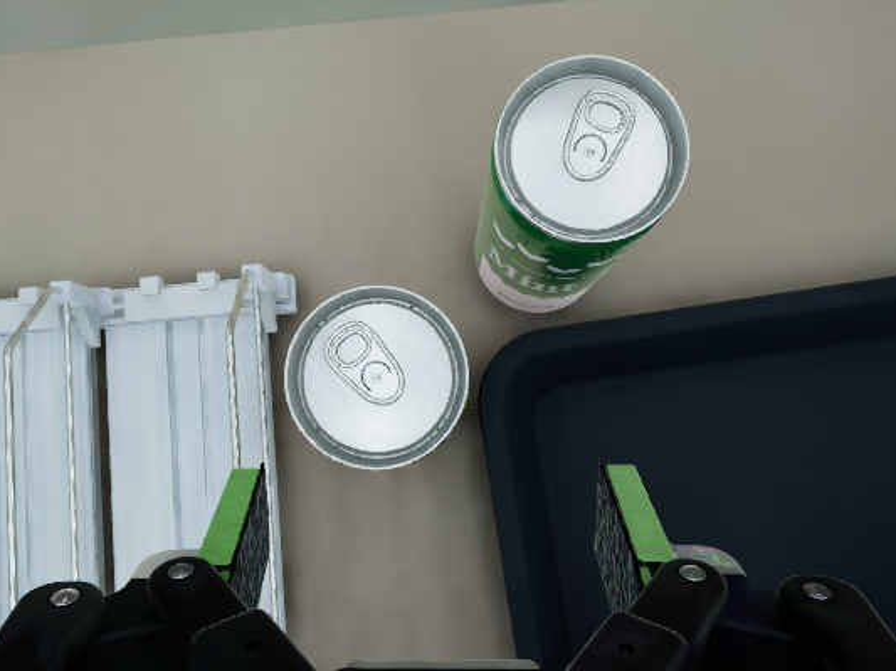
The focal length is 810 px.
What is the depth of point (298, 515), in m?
0.341
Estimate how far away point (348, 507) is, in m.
0.341
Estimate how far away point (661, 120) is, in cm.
22.4
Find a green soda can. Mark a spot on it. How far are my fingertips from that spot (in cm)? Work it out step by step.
Where the fingertips would meet: pixel (431, 485), depth ≈ 20.0 cm
Green soda can: pixel (555, 179), depth ≈ 22.0 cm
Forward = object depth - fingertip depth = 22.0 - 20.0 = 2.0 cm
Right of the fingertips ≈ 3.4 cm
Down from the fingertips ≈ -7.9 cm
Straight-line distance = sqrt(forward^2 + right^2 + down^2) = sqrt(2.0^2 + 3.4^2 + (-7.9)^2) = 8.8 cm
